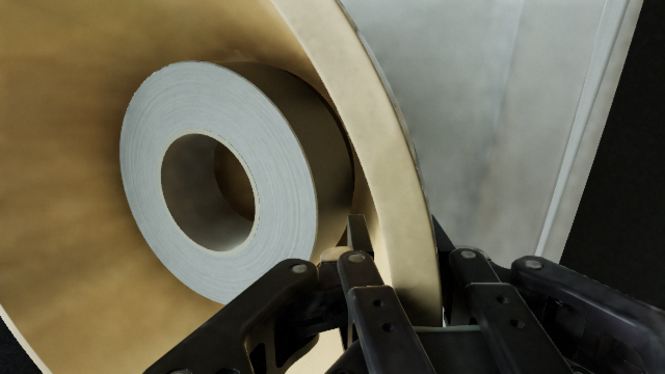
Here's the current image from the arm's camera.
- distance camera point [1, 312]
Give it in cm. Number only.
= 25.1
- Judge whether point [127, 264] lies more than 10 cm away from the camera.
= Yes
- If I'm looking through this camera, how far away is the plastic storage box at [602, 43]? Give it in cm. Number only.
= 20.5
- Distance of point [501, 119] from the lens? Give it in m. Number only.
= 0.233
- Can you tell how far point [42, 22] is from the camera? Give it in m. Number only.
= 0.209
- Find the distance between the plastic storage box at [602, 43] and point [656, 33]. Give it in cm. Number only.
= 17.2
